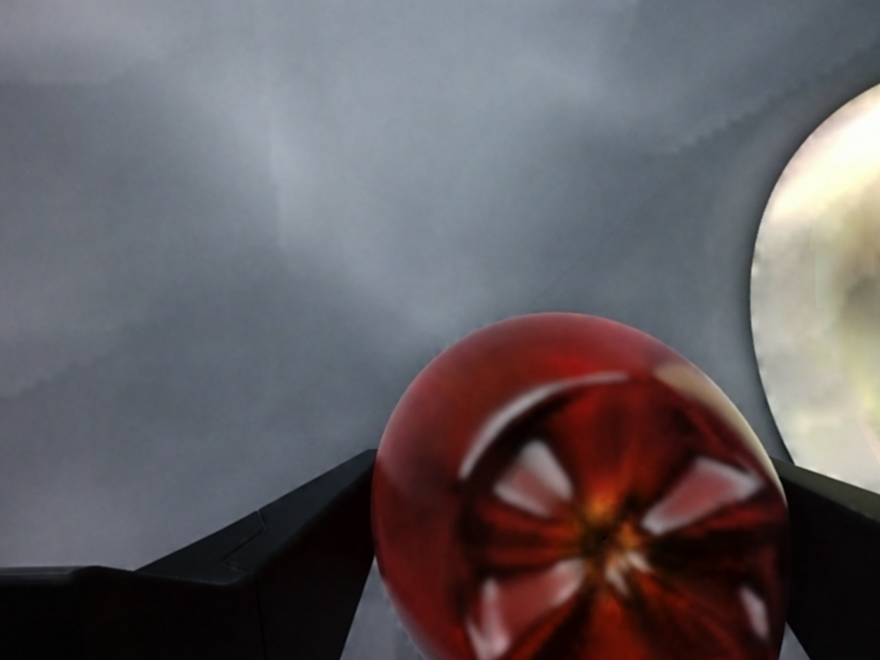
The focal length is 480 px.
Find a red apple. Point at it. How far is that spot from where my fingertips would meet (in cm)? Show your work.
Where the fingertips would meet: pixel (544, 469), depth ≈ 10.9 cm
Red apple: pixel (610, 463), depth ≈ 5.8 cm
Forward = object depth - fingertip depth = 5.8 - 10.9 = -5.1 cm
Right of the fingertips ≈ 0.2 cm
Down from the fingertips ≈ -1.8 cm
Straight-line distance = √(forward² + right² + down²) = √((-5.1)² + 0.2² + (-1.8)²) = 5.4 cm
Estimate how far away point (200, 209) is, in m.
0.158
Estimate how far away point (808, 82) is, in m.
0.169
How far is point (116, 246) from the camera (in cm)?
15.5
